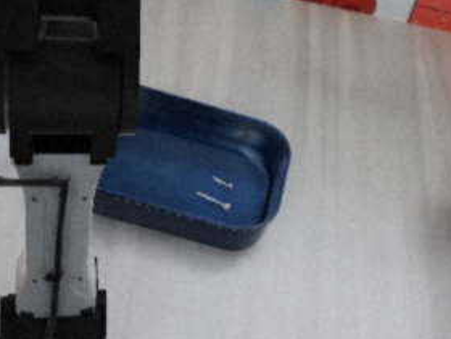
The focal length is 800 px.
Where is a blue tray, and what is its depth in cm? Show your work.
Position in the image: (136, 183)
Edge pixels: (176, 237), (214, 106)
Span in pixels = sqrt((214 - 176)^2 + (237 - 106)^2) = 136 px
Real span ≈ 16.9 cm
Depth = focal length * real span / span in pixels = 800 * 16.9 / 136 = 99.4 cm
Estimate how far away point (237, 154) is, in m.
1.004
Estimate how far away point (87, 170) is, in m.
0.534
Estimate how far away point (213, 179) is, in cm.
97.0
